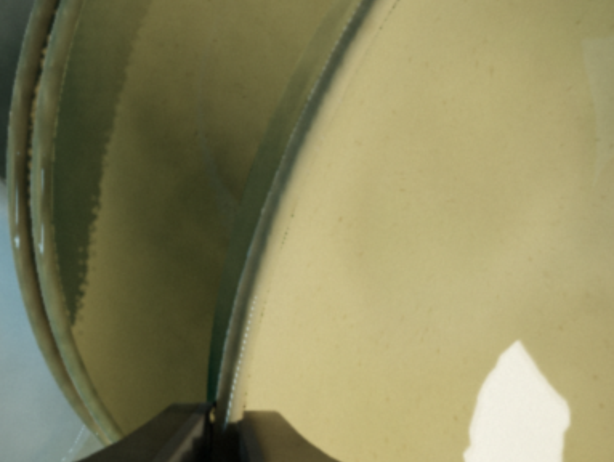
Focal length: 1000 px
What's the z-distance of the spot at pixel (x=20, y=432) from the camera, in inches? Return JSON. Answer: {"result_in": 10.4}
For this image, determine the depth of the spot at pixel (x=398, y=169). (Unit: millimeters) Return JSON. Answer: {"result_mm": 229}
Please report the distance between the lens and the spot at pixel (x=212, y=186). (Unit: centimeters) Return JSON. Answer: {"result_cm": 28.9}
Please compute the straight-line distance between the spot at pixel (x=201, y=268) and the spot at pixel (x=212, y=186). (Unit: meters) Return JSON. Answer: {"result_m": 0.025}
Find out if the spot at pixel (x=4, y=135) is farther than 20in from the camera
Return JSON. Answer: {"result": false}
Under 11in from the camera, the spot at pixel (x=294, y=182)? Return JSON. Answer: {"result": true}
